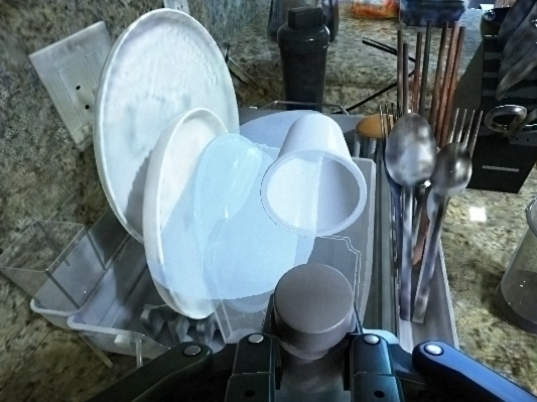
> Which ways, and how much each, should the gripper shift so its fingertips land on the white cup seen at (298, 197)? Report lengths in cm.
left by 0.9 cm, up by 3.3 cm and forward by 14.7 cm
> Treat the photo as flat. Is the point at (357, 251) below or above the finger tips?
above
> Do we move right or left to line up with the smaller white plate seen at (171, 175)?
left
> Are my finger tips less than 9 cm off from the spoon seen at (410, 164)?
no
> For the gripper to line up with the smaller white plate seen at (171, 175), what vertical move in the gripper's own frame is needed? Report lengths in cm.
up by 5.2 cm
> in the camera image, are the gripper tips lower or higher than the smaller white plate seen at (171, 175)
lower
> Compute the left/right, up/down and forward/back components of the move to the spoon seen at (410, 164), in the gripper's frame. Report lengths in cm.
right by 8.7 cm, up by 6.0 cm and forward by 15.5 cm
